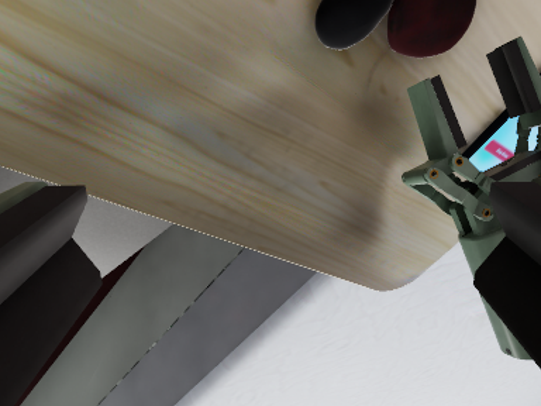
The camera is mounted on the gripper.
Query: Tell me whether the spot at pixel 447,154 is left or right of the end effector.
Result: For the spot at pixel 447,154, it's right.
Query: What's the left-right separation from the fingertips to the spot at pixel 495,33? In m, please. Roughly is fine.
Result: Probably 0.19 m right.
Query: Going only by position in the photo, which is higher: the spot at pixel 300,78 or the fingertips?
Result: The spot at pixel 300,78 is higher in the photo.
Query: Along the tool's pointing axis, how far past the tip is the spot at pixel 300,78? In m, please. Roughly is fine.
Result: That'd be 0.31 m.
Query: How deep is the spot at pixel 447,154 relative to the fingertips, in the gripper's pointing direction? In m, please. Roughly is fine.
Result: About 0.20 m, forward only.
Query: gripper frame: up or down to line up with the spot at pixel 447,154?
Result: Go down.
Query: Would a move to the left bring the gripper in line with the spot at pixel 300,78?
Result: No
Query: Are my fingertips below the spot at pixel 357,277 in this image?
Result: No.
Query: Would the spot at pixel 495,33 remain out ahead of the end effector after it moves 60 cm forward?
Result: No
